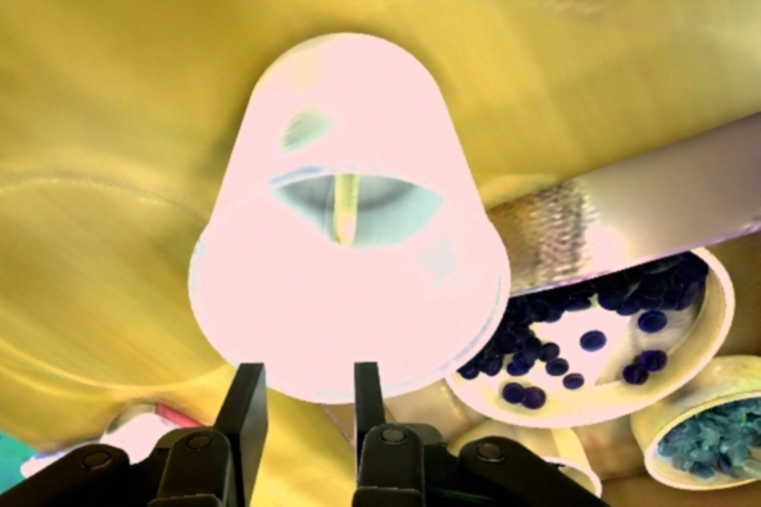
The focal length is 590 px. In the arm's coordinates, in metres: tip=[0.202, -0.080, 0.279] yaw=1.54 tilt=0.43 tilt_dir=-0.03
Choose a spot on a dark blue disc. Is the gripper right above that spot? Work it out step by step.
Dark blue disc: pixel (647, 325)
Where the gripper would land: (324, 108)
Offset right in the picture ≈ 0.212 m
Offset up in the picture ≈ -0.152 m
Picture right, in the arm's axes = (cos(yaw), sin(yaw)) = (cos(1.54), sin(1.54)) = (0.031, 1.000)
Picture up, in the arm's axes = (-sin(yaw), cos(yaw)) = (-1.000, 0.031)
Move = offset right × picture right + offset up × picture up = 0.212 × (0.031, 1.000) + (-0.152) × (-1.000, 0.031) = (0.159, 0.207) m
Target = tip + move = (0.202, -0.080) + (0.159, 0.207) = (0.361, 0.127) m
Length of the move = √(0.159² + 0.207²) = 0.261 m
Lined up (within 0.02 m)? 0.261 ≥ 0.02, so no
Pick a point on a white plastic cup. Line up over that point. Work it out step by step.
White plastic cup: pixel (394, 312)
Where the gripper would land: (324, 108)
Offset right in the picture ≈ 0.033 m
Offset up in the picture ≈ -0.061 m
Picture right, in the arm's axes = (cos(yaw), sin(yaw)) = (cos(1.54), sin(1.54)) = (0.031, 1.000)
Picture up, in the arm's axes = (-sin(yaw), cos(yaw)) = (-1.000, 0.031)
Move = offset right × picture right + offset up × picture up = 0.033 × (0.031, 1.000) + (-0.061) × (-1.000, 0.031) = (0.062, 0.031) m
Target = tip + move = (0.202, -0.080) + (0.062, 0.031) = (0.264, -0.049) m
Length of the move = √(0.062² + 0.031²) = 0.069 m
Lined up to begin with (within 0.02 m)? 0.069 ≥ 0.02, so no
